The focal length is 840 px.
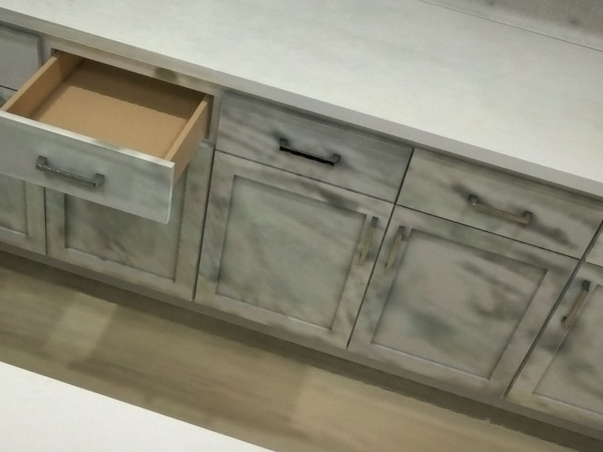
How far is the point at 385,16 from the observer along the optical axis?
2.259 meters

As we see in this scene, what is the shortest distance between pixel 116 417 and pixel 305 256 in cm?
110.4

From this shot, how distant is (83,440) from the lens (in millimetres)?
1156

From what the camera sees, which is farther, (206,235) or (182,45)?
(206,235)

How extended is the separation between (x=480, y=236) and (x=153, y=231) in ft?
2.931

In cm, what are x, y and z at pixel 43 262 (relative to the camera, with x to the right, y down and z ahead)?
(-82.4, 11.8, 265.7)

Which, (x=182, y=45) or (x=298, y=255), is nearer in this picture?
(x=182, y=45)

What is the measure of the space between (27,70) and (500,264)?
1.275m

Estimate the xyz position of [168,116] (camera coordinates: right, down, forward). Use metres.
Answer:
(-0.331, -0.273, 2.073)

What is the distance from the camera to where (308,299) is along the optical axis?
234.3 cm

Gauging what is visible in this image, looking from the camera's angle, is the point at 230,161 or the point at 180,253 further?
the point at 180,253

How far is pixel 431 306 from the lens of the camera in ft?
7.367

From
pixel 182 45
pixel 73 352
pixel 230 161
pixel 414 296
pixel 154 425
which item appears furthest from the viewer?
pixel 73 352

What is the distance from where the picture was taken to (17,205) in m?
2.392

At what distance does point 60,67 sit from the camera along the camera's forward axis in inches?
80.97

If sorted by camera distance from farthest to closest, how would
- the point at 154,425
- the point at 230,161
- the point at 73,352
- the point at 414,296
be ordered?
the point at 73,352 > the point at 414,296 > the point at 230,161 > the point at 154,425

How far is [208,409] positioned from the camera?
7.760ft

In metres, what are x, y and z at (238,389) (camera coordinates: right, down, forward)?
(-0.184, 0.476, 2.436)

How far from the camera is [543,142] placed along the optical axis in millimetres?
1935

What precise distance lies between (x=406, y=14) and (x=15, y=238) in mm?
1302

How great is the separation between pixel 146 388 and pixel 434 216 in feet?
3.173

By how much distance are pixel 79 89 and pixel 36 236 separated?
558 mm

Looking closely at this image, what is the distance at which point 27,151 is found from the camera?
1811 mm
